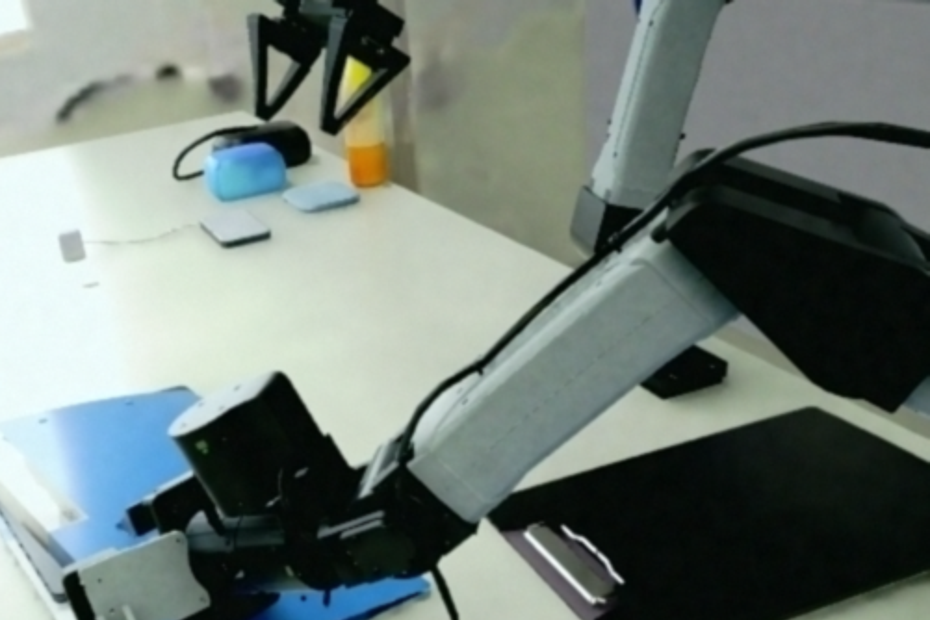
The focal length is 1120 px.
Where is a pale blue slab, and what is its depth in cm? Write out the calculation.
Position in the image: (301, 197)
Edges: (287, 203), (354, 190)
Apparent size = √((354 - 287)² + (203 - 190)²) = 68 px
Physical size ≈ 10.2 cm
Depth = focal length × physical size / apparent size = 1120 × 10.2 / 68 = 168.0 cm
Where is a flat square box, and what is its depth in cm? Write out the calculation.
Position in the image: (247, 225)
Edges: (208, 235), (263, 222)
Apparent size = √((263 - 208)² + (235 - 222)²) = 57 px
Physical size ≈ 8.1 cm
Depth = focal length × physical size / apparent size = 1120 × 8.1 / 57 = 159.2 cm
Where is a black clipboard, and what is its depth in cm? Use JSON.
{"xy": [641, 580], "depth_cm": 75.4}
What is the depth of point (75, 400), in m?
1.159
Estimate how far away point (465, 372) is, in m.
0.575
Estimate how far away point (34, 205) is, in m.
1.915
